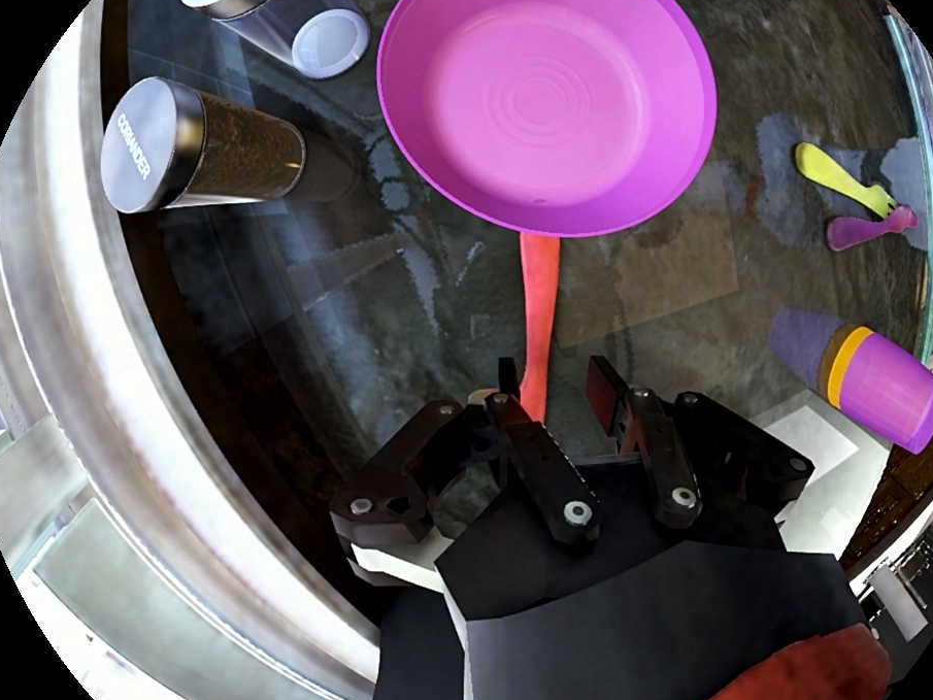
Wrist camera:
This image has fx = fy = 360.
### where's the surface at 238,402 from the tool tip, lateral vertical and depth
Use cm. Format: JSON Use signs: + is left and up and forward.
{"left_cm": 18.8, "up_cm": -2.9, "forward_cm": 2.0}

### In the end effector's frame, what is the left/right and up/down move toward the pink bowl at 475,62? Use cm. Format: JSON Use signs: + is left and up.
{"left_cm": 3.4, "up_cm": 14.5}

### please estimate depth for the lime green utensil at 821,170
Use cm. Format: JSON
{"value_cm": 14.4}

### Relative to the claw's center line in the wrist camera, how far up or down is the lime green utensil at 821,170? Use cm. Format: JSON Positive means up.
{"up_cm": 12.7}

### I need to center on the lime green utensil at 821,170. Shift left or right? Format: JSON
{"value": "right"}

